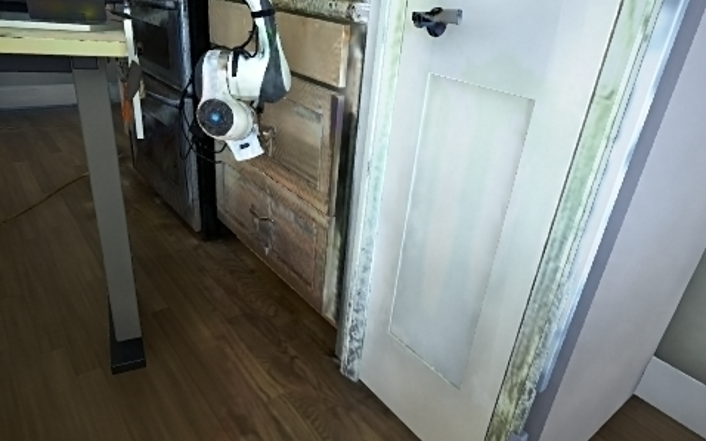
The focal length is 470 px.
Prompt: Does the camera see the drawer at pixel [241, 192] from a shorter distance than the spot at [519, 245]?
Response: nope

Prompt: Compute the norm of the vector from the drawer at pixel [241, 192] to the spot at [519, 245]. Report lengths in feet. Number only.
Response: 3.4

Prompt: Between the spot at [180, 241] and the spot at [276, 62], which is at greater depth?
Response: spot at [180, 241]

Prompt: What's the camera-distance offset of the spot at [154, 5] beyond the spot at [197, 394] in feet? Number only.
Response: 1.0

Prompt: For this image, determine the depth of the spot at [621, 182]. Report lengths in feet. Number only.
Response: 2.0

Prompt: What's the depth to the spot at [98, 275] in feet? Number only.
Response: 5.2

